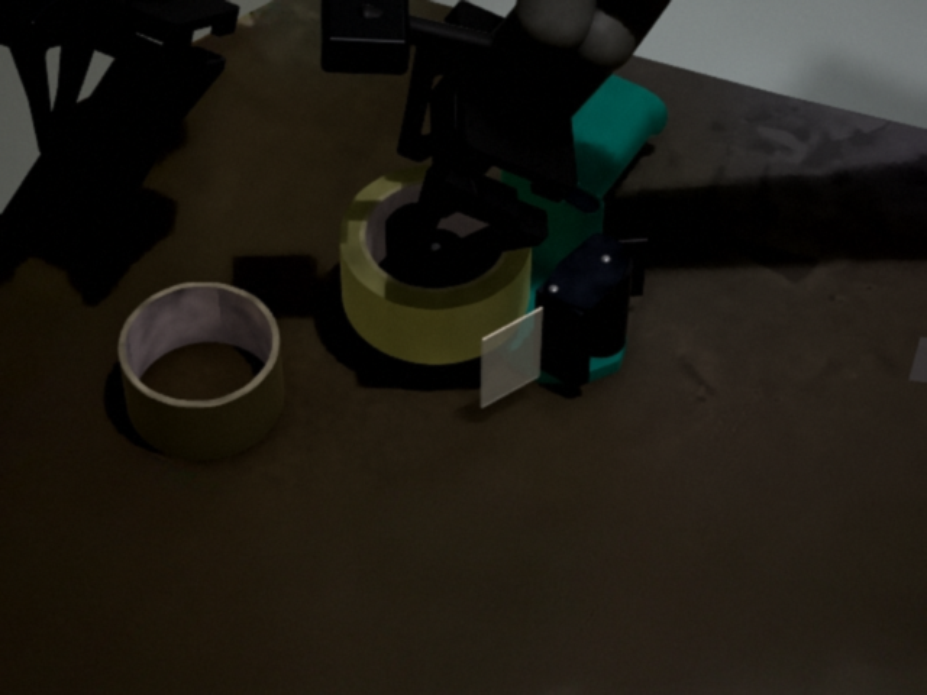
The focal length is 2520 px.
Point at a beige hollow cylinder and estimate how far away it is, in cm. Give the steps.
Location: (232, 435)
Endpoints: (191, 282), (213, 458)
Span in the image = sqrt((213 - 191)**2 + (458 - 282)**2) = 177 px
Physical span ~ 9.6 cm
Distance = focal length * physical span / span in the image = 2520 * 9.6 / 177 = 136.7 cm
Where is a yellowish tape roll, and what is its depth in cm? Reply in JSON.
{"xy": [420, 330], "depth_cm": 131.4}
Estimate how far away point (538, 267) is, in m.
1.40
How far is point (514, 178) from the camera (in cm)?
136.4
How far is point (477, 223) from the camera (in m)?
1.37
